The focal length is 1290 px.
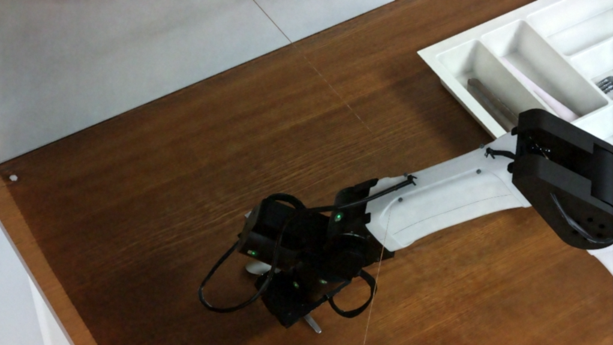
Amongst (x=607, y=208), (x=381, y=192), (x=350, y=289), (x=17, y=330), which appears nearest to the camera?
(x=607, y=208)

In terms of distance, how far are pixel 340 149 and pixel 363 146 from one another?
32 mm

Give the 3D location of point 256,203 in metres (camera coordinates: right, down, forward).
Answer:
(-0.066, 0.040, 1.699)

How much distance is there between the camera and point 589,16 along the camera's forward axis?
194.7cm

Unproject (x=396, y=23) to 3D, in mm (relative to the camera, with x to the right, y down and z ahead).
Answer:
(134, -223, 1933)

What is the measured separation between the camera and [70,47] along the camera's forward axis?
1.664 metres

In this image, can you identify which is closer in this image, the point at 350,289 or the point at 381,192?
the point at 381,192

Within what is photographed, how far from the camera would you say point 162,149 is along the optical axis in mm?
1758

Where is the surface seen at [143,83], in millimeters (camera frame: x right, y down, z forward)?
(-225, -123, 1784)

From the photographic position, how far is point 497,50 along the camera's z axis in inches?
73.95

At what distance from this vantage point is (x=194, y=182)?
1.720 metres

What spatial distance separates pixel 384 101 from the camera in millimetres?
1826

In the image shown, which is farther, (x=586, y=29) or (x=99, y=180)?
(x=586, y=29)

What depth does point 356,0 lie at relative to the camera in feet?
6.294

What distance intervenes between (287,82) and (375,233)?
0.566m

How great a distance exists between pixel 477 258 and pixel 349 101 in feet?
1.044

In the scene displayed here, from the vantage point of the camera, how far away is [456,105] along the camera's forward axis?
1823 mm

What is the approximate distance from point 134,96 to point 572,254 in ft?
2.073

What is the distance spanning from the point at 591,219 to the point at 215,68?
763mm

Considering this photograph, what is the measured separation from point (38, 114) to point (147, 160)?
6.17 inches

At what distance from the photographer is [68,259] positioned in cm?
163.2

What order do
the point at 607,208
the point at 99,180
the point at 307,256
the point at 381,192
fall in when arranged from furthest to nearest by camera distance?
the point at 99,180 > the point at 307,256 > the point at 381,192 > the point at 607,208

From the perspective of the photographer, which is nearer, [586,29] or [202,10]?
[202,10]
